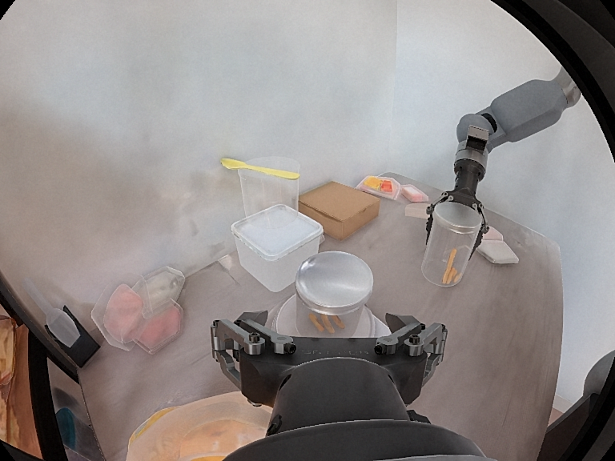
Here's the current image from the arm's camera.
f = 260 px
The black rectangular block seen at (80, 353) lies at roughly 27.3 cm from the camera.
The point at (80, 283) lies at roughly 32.0 cm from the camera.
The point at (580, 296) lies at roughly 51.0 cm from the camera.
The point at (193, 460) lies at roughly 13.9 cm from the camera.
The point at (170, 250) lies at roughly 44.8 cm from the camera.
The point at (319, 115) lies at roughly 59.0 cm from the camera.
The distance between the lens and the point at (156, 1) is 22.8 cm.
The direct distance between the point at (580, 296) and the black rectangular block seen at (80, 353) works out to 135.5 cm.
